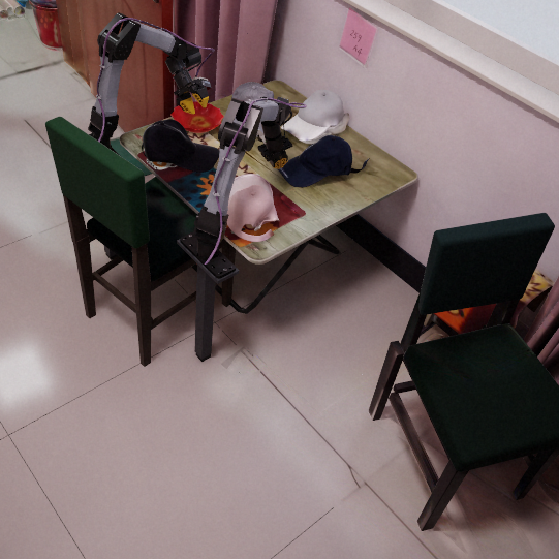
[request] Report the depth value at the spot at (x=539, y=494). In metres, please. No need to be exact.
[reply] From the viewpoint of this photo, the spot at (x=539, y=494) is 2.1 m away.
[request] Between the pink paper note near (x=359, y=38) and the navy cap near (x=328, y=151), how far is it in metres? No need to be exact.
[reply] The navy cap near (x=328, y=151) and the pink paper note near (x=359, y=38) sit about 0.4 m from each other.
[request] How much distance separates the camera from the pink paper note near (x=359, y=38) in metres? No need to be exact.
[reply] From the viewpoint of this photo, the pink paper note near (x=359, y=38) is 2.4 m away.
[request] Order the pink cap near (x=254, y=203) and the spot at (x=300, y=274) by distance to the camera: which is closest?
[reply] The nearer to the camera, of the pink cap near (x=254, y=203) and the spot at (x=300, y=274), is the pink cap near (x=254, y=203).
